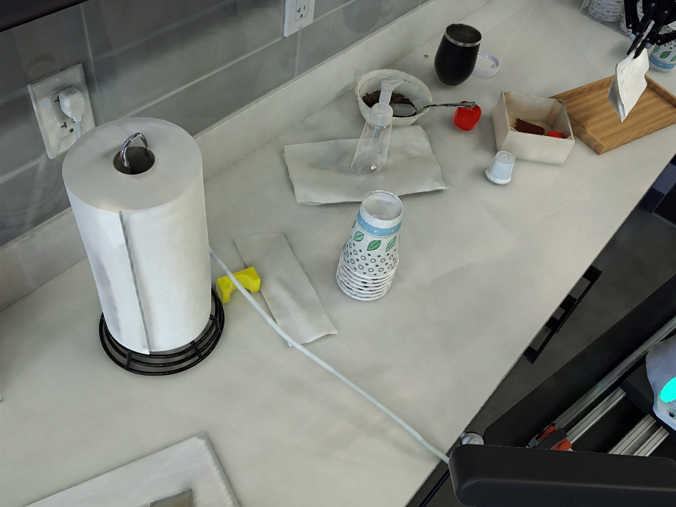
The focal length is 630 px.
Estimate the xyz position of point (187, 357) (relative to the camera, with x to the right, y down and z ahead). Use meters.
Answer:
(-0.206, 0.143, 0.861)

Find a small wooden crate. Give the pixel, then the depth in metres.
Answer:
[511, 142], 1.222 metres

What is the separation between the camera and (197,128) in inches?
40.11

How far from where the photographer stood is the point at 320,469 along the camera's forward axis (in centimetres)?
80.9

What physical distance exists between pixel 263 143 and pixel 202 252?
0.479m

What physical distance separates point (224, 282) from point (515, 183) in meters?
0.604

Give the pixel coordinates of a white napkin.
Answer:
(620, 92)

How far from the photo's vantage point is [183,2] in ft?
2.760

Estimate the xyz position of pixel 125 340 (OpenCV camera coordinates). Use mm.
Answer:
(-276, 113, 813)

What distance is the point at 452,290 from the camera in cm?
102.0

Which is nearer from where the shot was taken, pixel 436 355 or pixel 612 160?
pixel 436 355

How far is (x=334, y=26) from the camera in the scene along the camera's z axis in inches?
45.61

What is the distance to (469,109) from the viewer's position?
49.48 inches

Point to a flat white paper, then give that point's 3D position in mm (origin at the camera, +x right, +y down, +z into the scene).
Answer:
(276,286), at (-95, 52, 971)

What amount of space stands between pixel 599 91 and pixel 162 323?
113.6 centimetres

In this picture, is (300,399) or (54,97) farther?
(300,399)

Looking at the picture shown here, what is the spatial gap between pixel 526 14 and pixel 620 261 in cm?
108.7

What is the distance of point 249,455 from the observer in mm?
808

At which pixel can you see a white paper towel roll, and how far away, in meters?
(151,244), 0.666 meters

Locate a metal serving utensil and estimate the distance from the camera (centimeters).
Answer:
[401, 109], 124.4 centimeters

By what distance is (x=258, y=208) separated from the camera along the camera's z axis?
1.081 meters

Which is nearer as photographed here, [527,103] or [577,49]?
[527,103]
